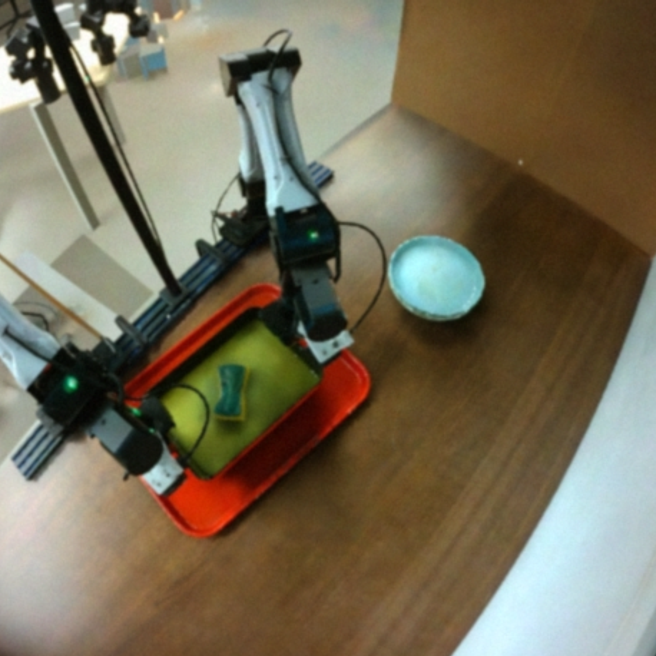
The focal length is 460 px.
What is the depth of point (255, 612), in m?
0.619
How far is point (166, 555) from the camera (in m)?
0.650
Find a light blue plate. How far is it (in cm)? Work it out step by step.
Pixel: (417, 262)
Edges: (403, 243), (469, 309)
Size in pixels = sqrt((469 - 403)**2 + (309 - 243)**2) = 93 px
True size ~ 18.4 cm
Distance = focal length * true size / size in pixels = 460 * 18.4 / 93 = 91.0 cm
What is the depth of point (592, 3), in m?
0.622
